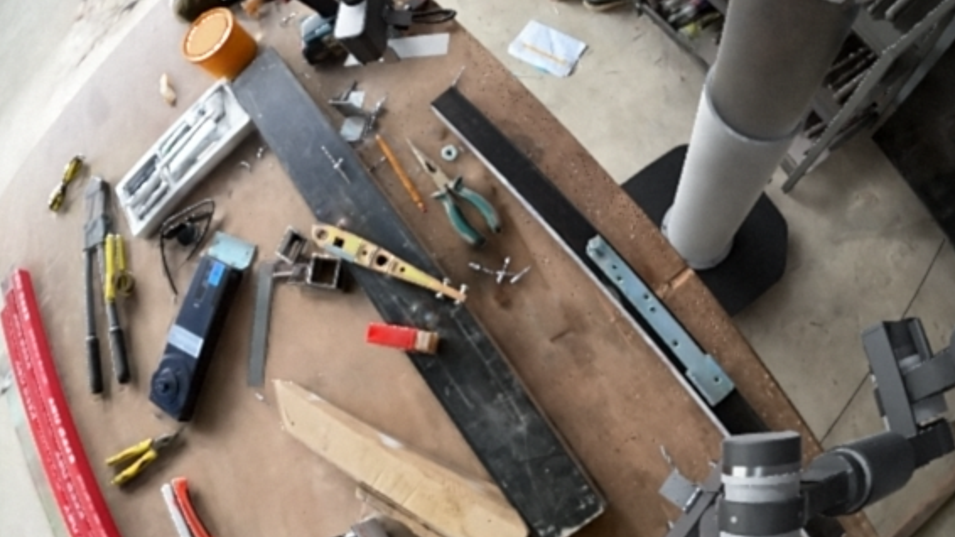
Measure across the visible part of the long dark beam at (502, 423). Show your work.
True size ≈ 41.6 cm
Edges: (402, 278), (576, 530)
Size in the image = √((576 − 402)² + (530 − 278)²) = 306 px
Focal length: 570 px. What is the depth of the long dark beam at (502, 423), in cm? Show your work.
Distance from the camera = focal length × true size / size in the image = 570 × 41.6 / 306 = 77.5 cm
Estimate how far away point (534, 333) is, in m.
0.79
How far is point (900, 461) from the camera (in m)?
0.37
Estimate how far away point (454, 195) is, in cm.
85.1
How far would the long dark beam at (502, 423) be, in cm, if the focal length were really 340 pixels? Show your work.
Distance from the camera = focal length × true size / size in the image = 340 × 41.6 / 306 = 46.2 cm
